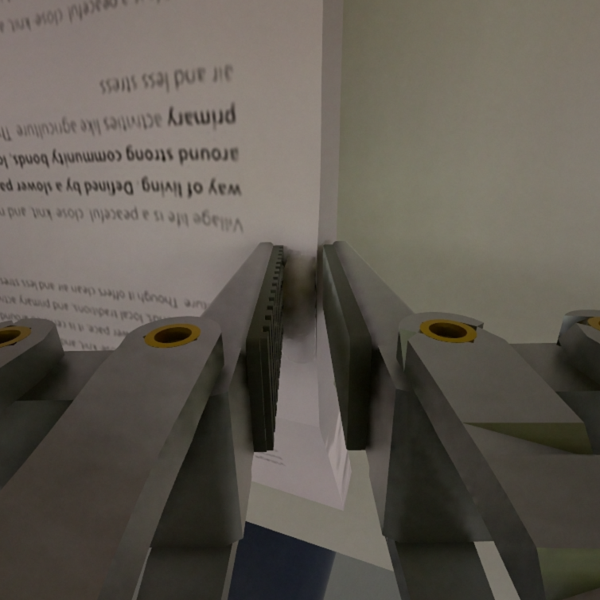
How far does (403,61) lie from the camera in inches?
7.96

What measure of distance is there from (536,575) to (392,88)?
0.774ft

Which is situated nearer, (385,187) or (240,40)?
(240,40)

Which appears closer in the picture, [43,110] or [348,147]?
[43,110]

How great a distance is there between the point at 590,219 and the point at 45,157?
0.26m

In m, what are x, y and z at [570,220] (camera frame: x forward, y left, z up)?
(0.200, -0.148, 0.044)

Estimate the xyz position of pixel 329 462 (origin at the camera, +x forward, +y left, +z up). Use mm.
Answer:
(152, -12, -67)

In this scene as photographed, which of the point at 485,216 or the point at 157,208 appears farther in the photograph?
the point at 485,216

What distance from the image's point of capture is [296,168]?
10.1cm

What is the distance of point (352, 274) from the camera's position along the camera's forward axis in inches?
3.03

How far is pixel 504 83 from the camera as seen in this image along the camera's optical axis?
0.624 feet

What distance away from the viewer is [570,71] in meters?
0.18

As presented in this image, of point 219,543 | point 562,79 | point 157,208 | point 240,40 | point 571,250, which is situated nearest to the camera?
point 219,543

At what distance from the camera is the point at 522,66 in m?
0.18

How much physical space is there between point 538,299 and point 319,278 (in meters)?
0.17

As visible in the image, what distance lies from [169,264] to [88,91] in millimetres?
59

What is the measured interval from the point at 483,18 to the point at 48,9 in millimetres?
191

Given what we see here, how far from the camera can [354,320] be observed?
0.06 metres

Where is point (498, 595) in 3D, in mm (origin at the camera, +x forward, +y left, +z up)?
(303, -165, -245)

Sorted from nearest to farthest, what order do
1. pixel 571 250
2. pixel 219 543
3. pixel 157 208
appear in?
pixel 219 543
pixel 157 208
pixel 571 250

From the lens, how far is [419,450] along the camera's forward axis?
1.58 inches

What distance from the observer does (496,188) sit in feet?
0.68

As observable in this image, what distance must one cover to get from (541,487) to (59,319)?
17.9cm
